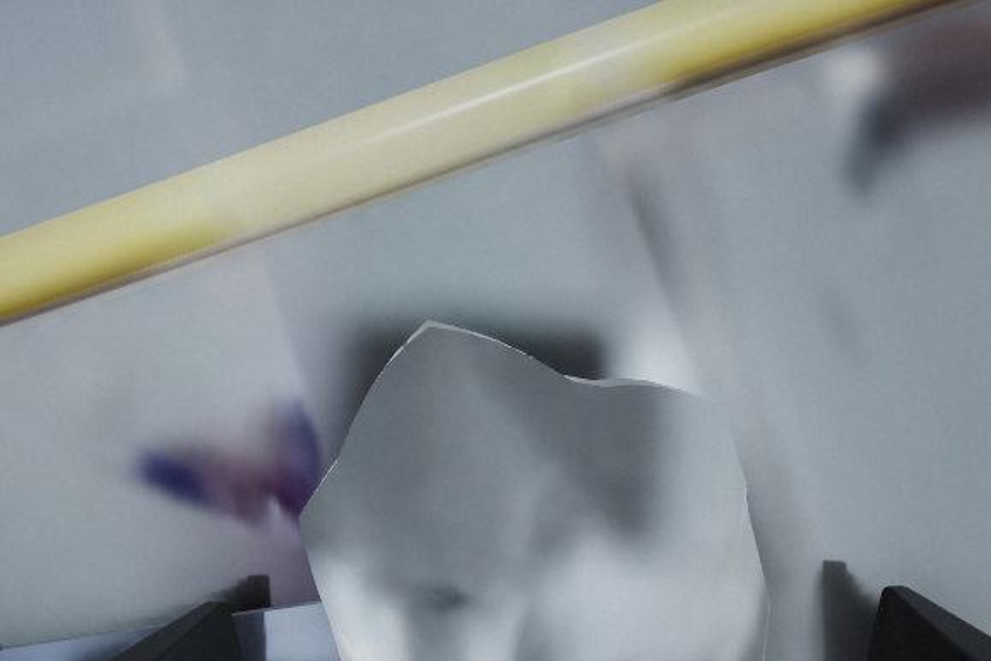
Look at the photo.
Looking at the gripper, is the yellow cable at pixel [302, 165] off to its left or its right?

Left.

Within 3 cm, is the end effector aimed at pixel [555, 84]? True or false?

False.

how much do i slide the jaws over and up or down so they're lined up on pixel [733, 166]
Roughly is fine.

Right 3 cm, up 5 cm.

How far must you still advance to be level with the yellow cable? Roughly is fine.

Around 4 cm.

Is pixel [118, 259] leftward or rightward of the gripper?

Left.

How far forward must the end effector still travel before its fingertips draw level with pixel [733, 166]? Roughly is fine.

Around 5 cm.

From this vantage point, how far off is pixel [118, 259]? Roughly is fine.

Around 13 cm.

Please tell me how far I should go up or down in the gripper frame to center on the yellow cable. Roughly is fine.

Up 5 cm.

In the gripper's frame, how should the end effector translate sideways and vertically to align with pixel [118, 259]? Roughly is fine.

Left 7 cm, up 4 cm.

